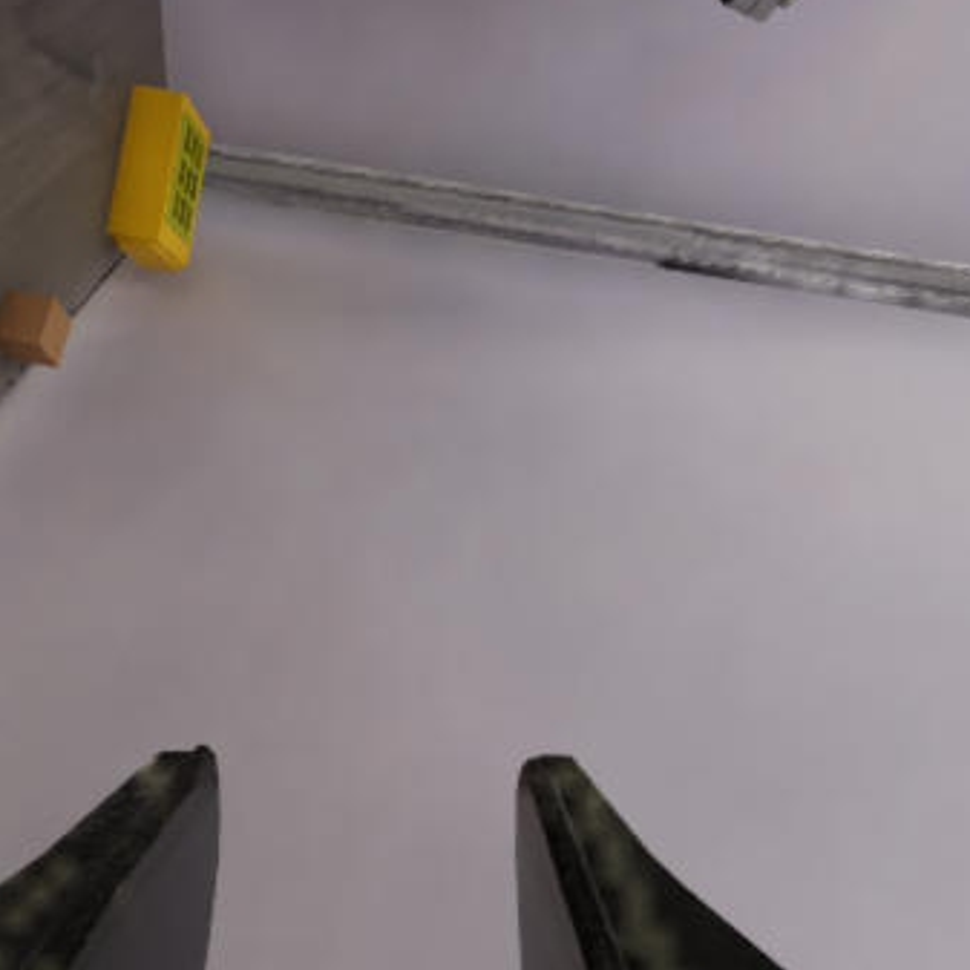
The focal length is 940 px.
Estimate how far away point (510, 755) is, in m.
0.40
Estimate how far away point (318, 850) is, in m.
0.36
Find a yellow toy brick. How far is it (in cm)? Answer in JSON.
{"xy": [139, 194], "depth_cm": 59.4}
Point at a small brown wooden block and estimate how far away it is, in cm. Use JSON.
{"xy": [27, 329], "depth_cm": 47.5}
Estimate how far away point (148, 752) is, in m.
0.38
